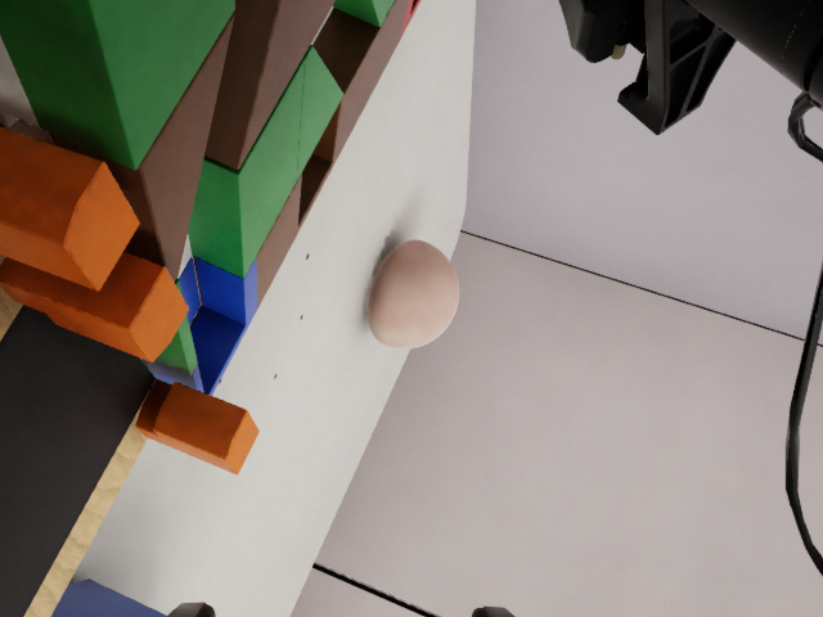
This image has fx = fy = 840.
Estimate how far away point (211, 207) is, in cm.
17.7
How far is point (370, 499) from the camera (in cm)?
70.1
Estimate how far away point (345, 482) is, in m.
0.66
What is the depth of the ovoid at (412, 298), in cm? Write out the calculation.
Actual span ≈ 6.6 cm
Edge pixels: (389, 346), (437, 249)
Span in pixels = √((437 - 389)² + (346 - 249)²) = 108 px
Depth = focal length × actual span / span in pixels = 840 × 6.6 / 108 = 51.3 cm
